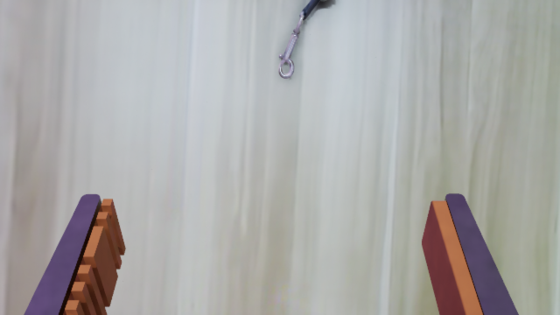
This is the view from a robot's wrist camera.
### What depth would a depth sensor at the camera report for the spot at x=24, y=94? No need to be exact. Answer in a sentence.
The distance between the lens and the spot at x=24, y=94 is 46 cm.

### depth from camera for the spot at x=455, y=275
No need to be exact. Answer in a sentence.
Measured from the camera, the spot at x=455, y=275 is 11 cm away.

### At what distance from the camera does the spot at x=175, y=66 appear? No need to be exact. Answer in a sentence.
The range from the camera to the spot at x=175, y=66 is 47 cm.

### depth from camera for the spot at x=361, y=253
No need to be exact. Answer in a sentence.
The spot at x=361, y=253 sits 47 cm from the camera.

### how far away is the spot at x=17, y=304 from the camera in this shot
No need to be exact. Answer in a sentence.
Measured from the camera, the spot at x=17, y=304 is 46 cm away.

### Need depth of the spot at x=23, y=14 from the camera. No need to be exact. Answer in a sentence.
Seen from the camera, the spot at x=23, y=14 lies at a depth of 46 cm.

